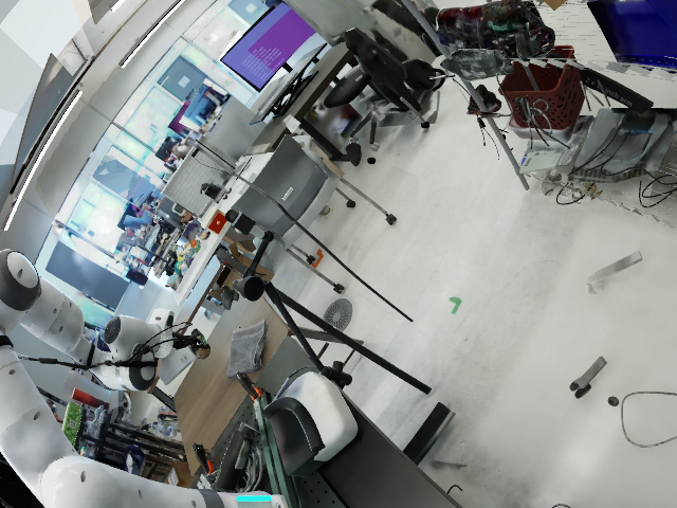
point (248, 310) z-depth (meters): 1.152
estimated depth of the grey towel near (242, 362) (meters): 0.987
sensor-to-chair near (294, 165) distance (meters): 1.669
farther from lens, point (188, 454) or point (504, 215): point (504, 215)
